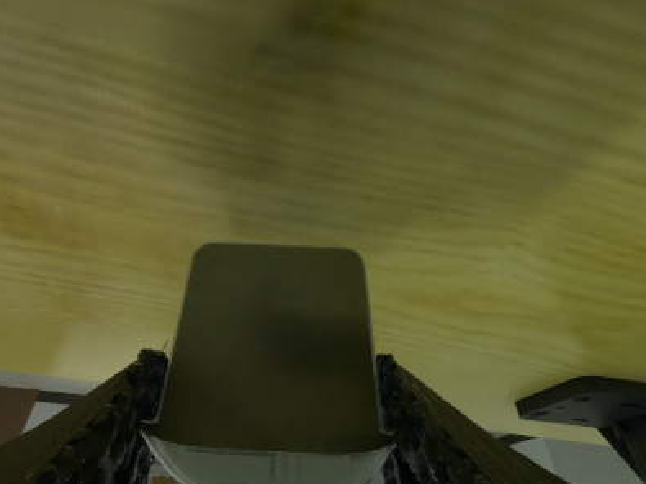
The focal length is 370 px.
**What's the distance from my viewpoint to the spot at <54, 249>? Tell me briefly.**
The spot at <54, 249> appears at a camera distance of 143 millimeters.

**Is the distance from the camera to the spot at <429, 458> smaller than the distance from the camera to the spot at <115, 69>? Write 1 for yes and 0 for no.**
1

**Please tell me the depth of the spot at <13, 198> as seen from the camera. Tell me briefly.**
In camera coordinates, the spot at <13, 198> has a depth of 119 millimeters.

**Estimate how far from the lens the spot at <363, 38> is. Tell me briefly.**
The range from the camera to the spot at <363, 38> is 85 millimeters.

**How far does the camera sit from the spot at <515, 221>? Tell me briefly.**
In camera coordinates, the spot at <515, 221> has a depth of 139 millimeters.

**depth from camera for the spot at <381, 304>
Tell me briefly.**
The depth of the spot at <381, 304> is 184 millimeters.

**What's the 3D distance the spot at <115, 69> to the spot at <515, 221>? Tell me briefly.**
Measured point to point, the spot at <115, 69> and the spot at <515, 221> are 134 millimeters apart.

